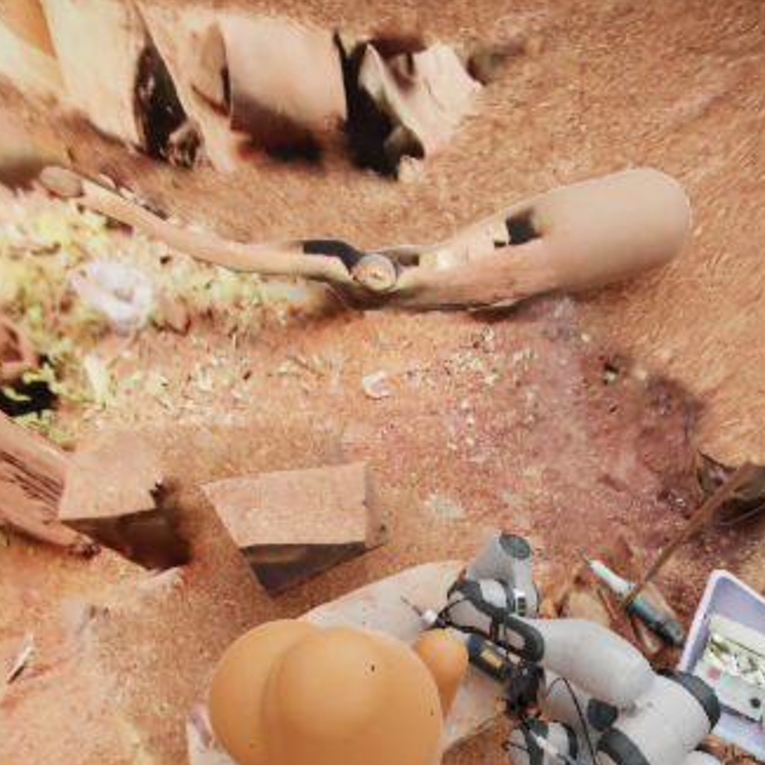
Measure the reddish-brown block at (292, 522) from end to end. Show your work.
Physical size ≈ 37.4 cm
Edges: (233, 542), (376, 495)
Apparent size = √((376 - 233)² + (542 - 495)²) = 151 px
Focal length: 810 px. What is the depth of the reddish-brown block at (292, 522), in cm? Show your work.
Distance = focal length · physical size / apparent size = 810 · 37.4 / 151 = 200.6 cm
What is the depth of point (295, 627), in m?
1.040
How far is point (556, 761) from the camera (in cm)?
144.1
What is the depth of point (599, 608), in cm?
212.1
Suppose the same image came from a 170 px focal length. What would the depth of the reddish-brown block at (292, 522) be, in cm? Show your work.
Distance = focal length · physical size / apparent size = 170 · 37.4 / 151 = 42.1 cm
